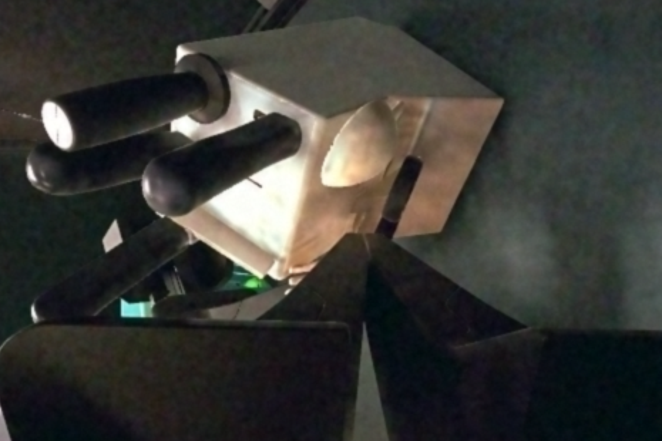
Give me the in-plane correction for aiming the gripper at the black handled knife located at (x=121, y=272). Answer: 7.7 centimetres left, then 2.9 centimetres down
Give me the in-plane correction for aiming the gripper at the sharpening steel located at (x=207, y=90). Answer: 4.8 centimetres left, then 2.9 centimetres up
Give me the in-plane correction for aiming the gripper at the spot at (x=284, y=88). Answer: 2.2 centimetres left, then 2.9 centimetres up
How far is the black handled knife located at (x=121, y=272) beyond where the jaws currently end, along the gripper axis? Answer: 3.9 centimetres
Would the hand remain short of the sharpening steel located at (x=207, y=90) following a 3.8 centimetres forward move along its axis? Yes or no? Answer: yes
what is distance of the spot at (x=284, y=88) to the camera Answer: 15.6 centimetres
